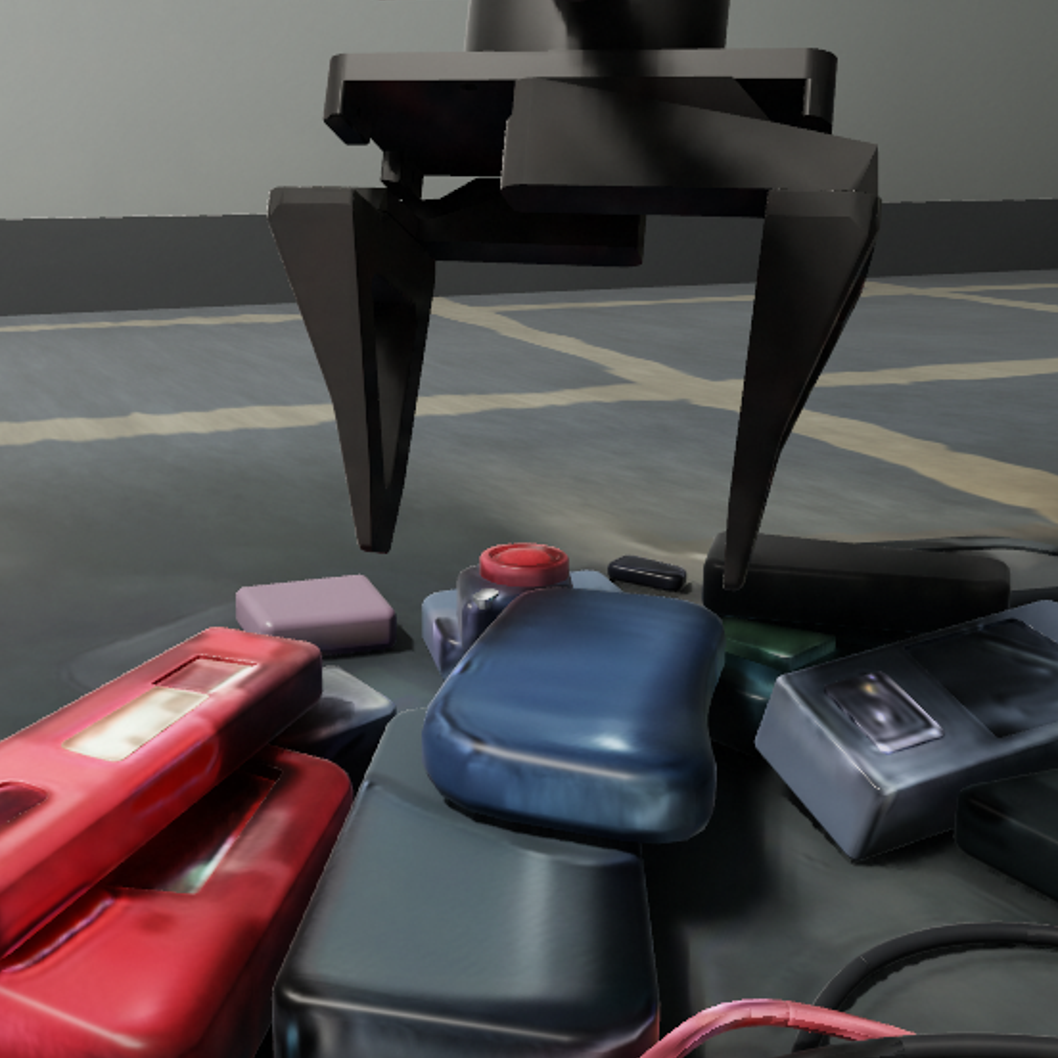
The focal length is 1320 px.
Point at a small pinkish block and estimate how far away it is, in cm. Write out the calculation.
Position in the image: (317, 621)
Edge pixels: (239, 626), (393, 609)
Span in the image = √((393 − 239)² + (626 − 609)²) = 155 px
Physical span ≈ 4.9 cm
Distance = focal length × physical span ÷ span in the image = 1320 × 4.9 ÷ 155 = 41.7 cm
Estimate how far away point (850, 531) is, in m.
0.522
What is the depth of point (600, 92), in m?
0.255
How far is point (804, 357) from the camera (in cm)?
24.7
